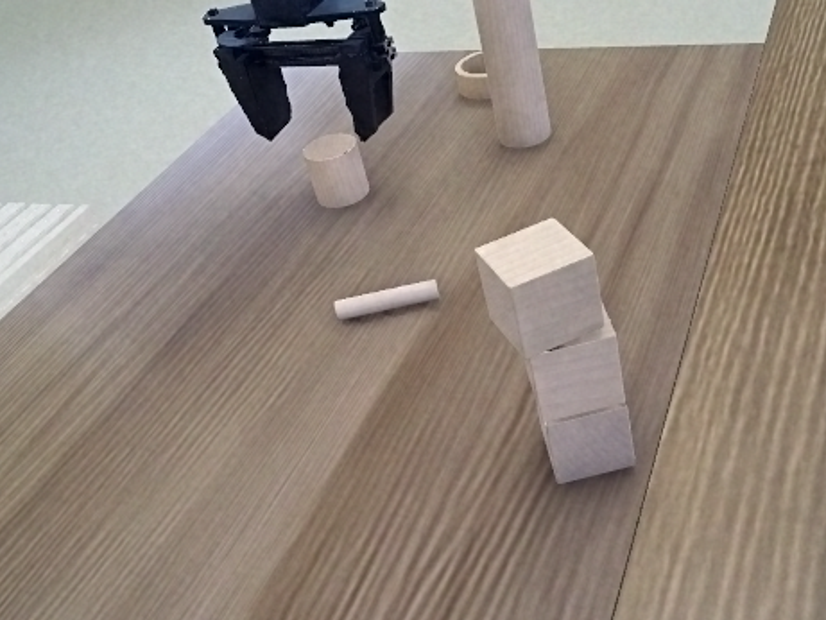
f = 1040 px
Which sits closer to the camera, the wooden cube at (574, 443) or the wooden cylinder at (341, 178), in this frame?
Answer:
The wooden cube.
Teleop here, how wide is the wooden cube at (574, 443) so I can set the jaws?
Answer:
Approximately 3.0 cm.
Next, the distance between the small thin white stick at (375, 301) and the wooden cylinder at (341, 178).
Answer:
Approximately 10.8 cm.
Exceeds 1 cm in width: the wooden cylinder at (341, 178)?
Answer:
Yep.
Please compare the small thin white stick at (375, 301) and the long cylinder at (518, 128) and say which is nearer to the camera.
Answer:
The small thin white stick.
